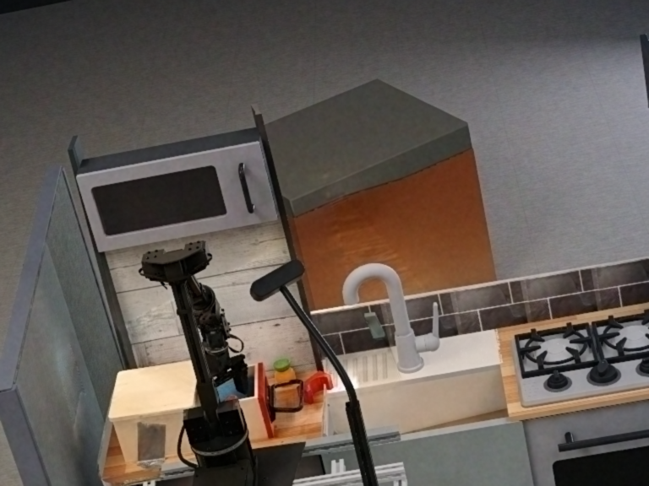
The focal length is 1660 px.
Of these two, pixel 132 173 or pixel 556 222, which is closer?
pixel 132 173

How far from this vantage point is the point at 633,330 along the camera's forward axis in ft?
9.560

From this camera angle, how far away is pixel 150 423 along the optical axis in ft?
9.379

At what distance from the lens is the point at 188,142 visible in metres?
2.848

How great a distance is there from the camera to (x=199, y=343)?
2585 mm

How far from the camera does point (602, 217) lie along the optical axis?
4448 millimetres

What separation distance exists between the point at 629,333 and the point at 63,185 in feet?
3.888

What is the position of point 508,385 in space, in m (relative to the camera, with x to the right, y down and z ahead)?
(0.318, 0.247, 2.875)

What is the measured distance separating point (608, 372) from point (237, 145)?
735 mm

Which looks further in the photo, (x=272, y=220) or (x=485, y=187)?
(x=485, y=187)

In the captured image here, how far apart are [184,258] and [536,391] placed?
67.4 cm

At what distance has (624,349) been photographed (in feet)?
9.358

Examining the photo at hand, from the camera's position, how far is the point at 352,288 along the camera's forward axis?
9.476ft

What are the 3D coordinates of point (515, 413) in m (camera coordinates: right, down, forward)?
(0.323, 0.287, 2.797)

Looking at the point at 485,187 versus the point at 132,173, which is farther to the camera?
the point at 485,187

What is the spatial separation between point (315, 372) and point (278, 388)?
0.076 meters

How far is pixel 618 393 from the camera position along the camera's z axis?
278.6cm
